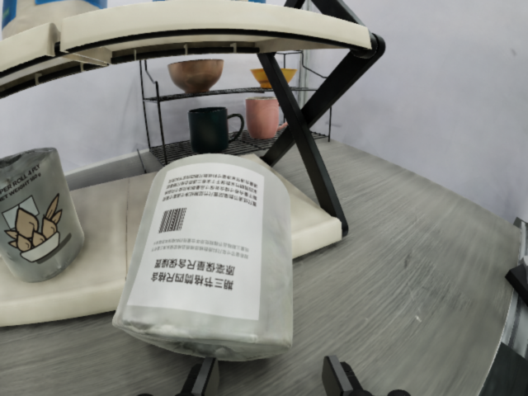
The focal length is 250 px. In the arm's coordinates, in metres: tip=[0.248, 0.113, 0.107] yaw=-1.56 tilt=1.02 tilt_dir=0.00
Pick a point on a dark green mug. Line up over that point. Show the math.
Dark green mug: pixel (204, 134)
Where the gripper would land: (269, 384)
Offset right in the image ≈ -0.125 m
Offset up in the image ≈ 0.417 m
Image right, in the arm's axes = (cos(yaw), sin(yaw)) = (cos(-1.56), sin(-1.56)) = (0.011, -1.000)
Image up, in the arm's axes = (-sin(yaw), cos(yaw)) = (1.000, 0.011)
Move = offset right × image right + offset up × image up = -0.125 × (0.011, -1.000) + 0.417 × (1.000, 0.011) = (0.416, 0.130) m
Goal = tip + move = (0.248, 0.113) + (0.416, 0.130) = (0.664, 0.243) m
Distance to move = √(0.416² + 0.130²) = 0.436 m
Lined up to begin with (within 0.02 m)? 0.436 ≥ 0.02, so no
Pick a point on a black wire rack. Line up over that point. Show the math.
Black wire rack: pixel (157, 98)
Where the gripper would land: (269, 384)
Offset right in the image ≈ -0.181 m
Offset up in the image ≈ 0.337 m
Image right, in the arm's axes = (cos(yaw), sin(yaw)) = (cos(-1.56), sin(-1.56)) = (0.011, -1.000)
Image up, in the arm's axes = (-sin(yaw), cos(yaw)) = (1.000, 0.011)
Move = offset right × image right + offset up × image up = -0.181 × (0.011, -1.000) + 0.337 × (1.000, 0.011) = (0.335, 0.185) m
Goal = tip + move = (0.248, 0.113) + (0.335, 0.185) = (0.583, 0.298) m
Distance to move = √(0.335² + 0.185²) = 0.383 m
Lined up to begin with (within 0.02 m)? 0.383 ≥ 0.02, so no
